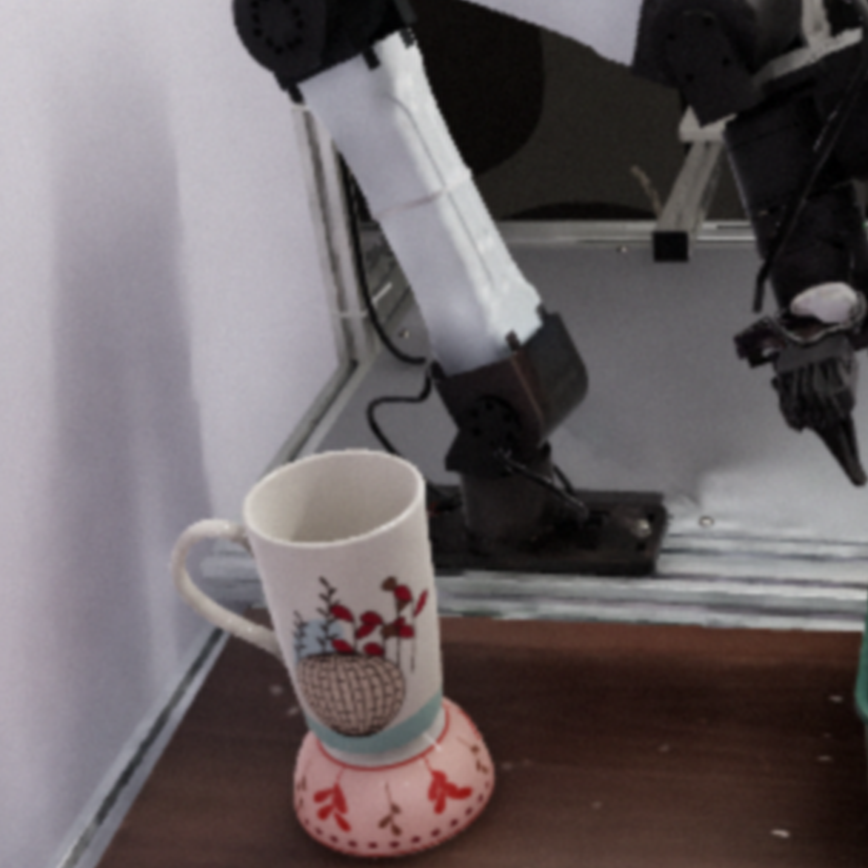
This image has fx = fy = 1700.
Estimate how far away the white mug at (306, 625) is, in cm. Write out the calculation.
Real span ≈ 14.6 cm
Edges: (290, 463), (318, 739)
Span in the image = √((318 − 290)² + (739 − 463)²) = 277 px
Depth = focal length × real span / span in the image = 1700 × 14.6 / 277 = 89.6 cm
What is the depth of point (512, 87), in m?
2.248
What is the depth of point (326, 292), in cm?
136.7
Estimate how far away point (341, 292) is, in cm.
137.5
